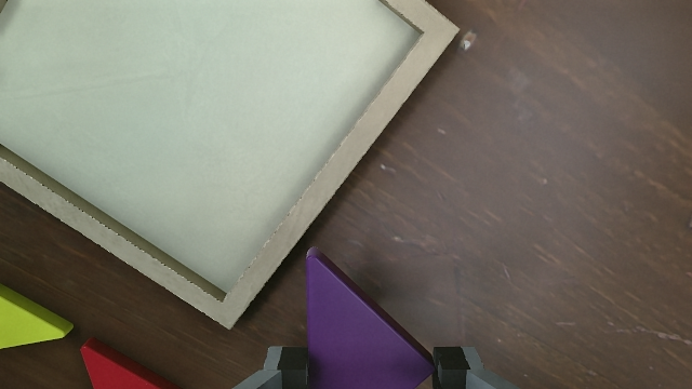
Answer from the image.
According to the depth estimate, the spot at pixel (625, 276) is twenty-two centimetres from the camera.
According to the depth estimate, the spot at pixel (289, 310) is twenty-three centimetres from the camera.
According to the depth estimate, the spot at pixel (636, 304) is twenty-three centimetres from the camera.
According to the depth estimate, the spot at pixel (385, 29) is twenty centimetres from the camera.
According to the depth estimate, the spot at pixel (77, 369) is twenty-four centimetres from the camera.
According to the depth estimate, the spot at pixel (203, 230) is twenty-two centimetres from the camera.
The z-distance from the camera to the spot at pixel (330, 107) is twenty centimetres.
